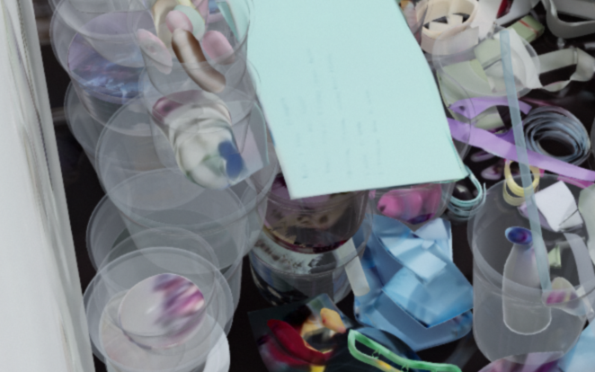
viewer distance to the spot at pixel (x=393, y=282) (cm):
119.2
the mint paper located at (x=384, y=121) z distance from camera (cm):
114.3
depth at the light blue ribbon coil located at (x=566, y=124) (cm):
136.6
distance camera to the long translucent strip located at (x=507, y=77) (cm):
116.2
